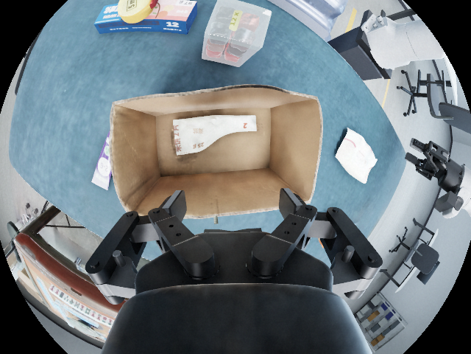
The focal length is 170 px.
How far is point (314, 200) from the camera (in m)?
0.397
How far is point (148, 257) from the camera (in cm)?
36.7
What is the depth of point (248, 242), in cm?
7.6
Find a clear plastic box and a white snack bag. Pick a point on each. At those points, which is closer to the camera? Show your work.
Clear plastic box: pixel (241, 54), depth ≈ 20.8 cm
White snack bag: pixel (196, 141), depth ≈ 28.1 cm
Comparison: 20.8 < 28.1
Closer to the camera: clear plastic box
